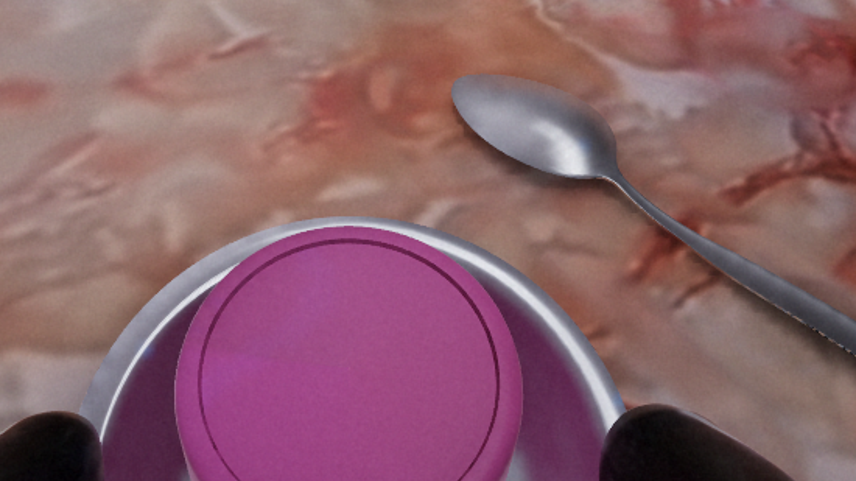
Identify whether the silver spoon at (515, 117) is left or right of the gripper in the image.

right

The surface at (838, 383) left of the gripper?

nope

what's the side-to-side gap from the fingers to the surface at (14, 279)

10.9 cm to the left

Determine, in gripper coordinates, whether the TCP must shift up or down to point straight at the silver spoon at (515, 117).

up

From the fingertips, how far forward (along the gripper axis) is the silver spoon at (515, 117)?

around 15.8 cm

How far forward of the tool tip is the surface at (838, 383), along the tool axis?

around 8.9 cm

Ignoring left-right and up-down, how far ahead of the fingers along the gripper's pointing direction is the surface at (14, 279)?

around 11.4 cm

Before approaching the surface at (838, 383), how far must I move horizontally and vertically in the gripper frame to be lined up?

14.8 cm to the right and 5.1 cm down

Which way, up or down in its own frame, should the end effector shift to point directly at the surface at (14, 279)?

down

